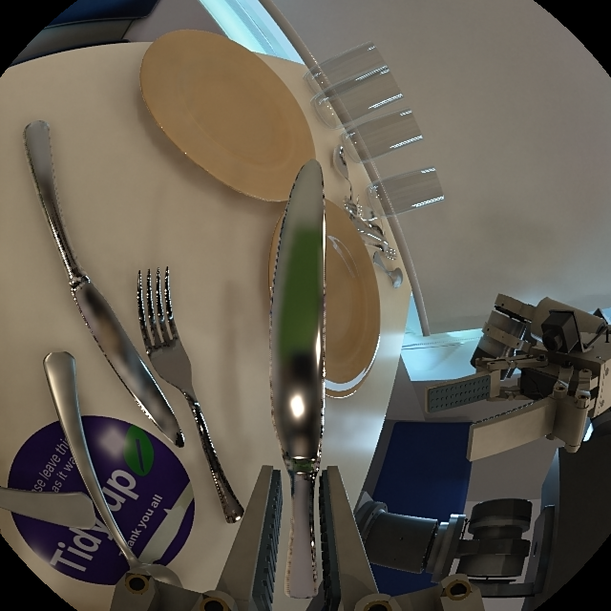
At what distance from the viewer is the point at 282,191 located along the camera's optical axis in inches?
8.84

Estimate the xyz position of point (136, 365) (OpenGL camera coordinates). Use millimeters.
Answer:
(-95, -34, -125)

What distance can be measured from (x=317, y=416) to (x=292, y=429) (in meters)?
0.01

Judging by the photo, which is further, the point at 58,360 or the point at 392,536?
the point at 392,536

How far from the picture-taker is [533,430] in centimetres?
9.2

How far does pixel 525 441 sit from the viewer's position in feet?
0.30

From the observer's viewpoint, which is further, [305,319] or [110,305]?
[110,305]

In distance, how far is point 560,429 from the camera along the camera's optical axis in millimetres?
83

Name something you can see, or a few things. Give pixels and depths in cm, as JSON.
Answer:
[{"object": "clear glass", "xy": [395, 127], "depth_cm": 34.2}, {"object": "tan plate", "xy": [192, 109], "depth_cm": 16.4}, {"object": "steel spoon", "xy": [63, 369], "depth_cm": 9.0}, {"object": "steel knife", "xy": [144, 380], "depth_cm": 12.7}, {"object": "steel fork", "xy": [168, 362], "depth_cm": 13.9}]

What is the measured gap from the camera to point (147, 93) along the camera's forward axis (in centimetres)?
11.5

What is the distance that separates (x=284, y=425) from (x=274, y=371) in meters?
0.02

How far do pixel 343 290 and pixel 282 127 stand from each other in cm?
21.5

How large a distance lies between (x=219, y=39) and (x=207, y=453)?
38.4 cm

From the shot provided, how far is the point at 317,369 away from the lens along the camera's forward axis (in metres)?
0.09

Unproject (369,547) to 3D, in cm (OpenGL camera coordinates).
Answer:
(10.0, -37.7, -27.7)

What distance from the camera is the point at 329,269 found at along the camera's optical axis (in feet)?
1.00

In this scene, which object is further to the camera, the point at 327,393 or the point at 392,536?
the point at 392,536

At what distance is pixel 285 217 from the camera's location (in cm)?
8.8
